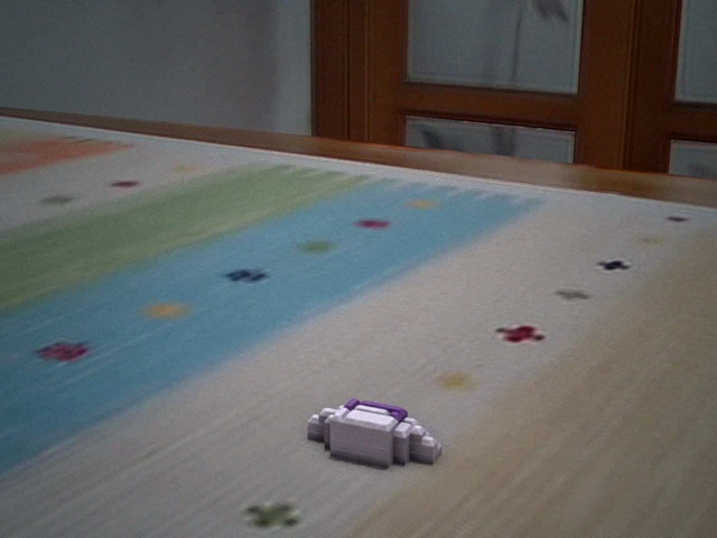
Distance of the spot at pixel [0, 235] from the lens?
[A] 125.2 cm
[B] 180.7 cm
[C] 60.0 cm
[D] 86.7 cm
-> C
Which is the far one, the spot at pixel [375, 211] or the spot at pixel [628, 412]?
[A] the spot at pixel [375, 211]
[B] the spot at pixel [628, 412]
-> A
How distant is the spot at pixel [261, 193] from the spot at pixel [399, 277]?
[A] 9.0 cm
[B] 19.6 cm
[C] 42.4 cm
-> B
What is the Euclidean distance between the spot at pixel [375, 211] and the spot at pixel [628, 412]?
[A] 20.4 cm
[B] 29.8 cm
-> B
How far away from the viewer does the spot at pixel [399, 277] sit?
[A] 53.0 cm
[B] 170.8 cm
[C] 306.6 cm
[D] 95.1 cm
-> A
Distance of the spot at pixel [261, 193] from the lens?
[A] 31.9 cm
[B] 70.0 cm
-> B
